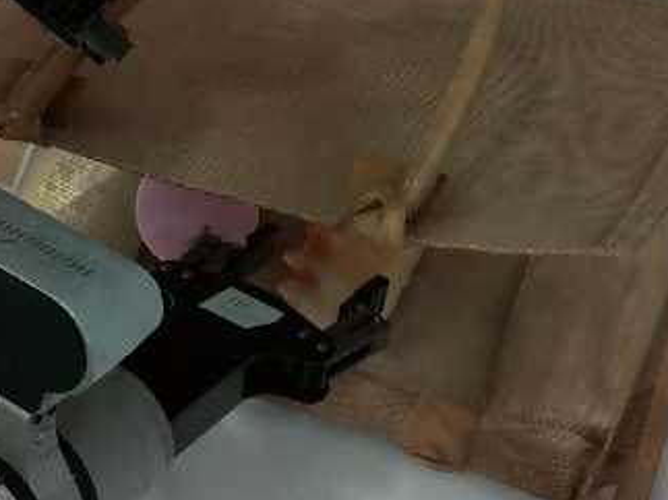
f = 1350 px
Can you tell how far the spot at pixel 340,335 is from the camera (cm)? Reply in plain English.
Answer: Around 57.4cm.
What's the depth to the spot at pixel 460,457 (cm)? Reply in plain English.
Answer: Looks like 65.8cm.
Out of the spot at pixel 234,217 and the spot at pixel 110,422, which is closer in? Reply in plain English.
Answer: The spot at pixel 110,422, it seems.
